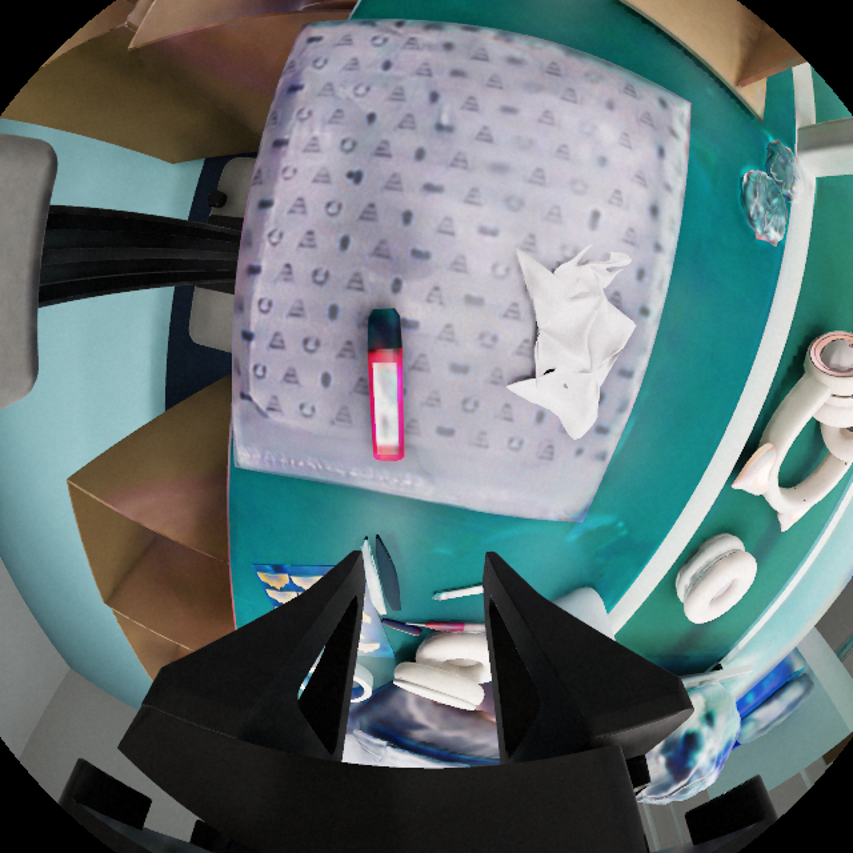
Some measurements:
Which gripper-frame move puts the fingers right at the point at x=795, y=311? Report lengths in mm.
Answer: 340 millimetres to the right, 109 millimetres up and 141 millimetres forward
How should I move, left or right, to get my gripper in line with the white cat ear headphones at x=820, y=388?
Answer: Right
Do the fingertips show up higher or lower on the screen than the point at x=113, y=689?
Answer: Higher
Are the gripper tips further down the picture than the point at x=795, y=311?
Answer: Yes
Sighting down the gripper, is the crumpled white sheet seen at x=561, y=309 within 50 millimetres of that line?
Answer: No
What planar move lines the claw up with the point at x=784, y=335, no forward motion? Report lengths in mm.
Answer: 316 millimetres to the right and 84 millimetres up
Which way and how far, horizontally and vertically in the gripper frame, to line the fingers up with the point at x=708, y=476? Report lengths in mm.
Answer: 250 millimetres to the right and 51 millimetres down
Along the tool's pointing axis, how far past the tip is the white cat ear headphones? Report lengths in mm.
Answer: ~94 millimetres
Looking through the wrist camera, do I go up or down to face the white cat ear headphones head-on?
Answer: Up
